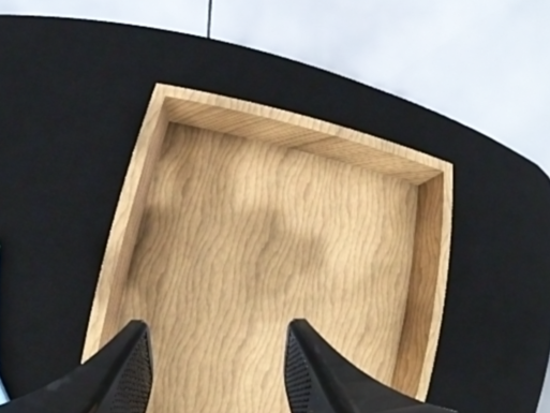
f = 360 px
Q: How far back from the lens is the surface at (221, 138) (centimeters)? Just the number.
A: 24.5
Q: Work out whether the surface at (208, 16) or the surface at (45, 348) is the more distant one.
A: surface at (208, 16)
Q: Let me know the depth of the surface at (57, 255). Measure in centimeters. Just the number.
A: 20.7
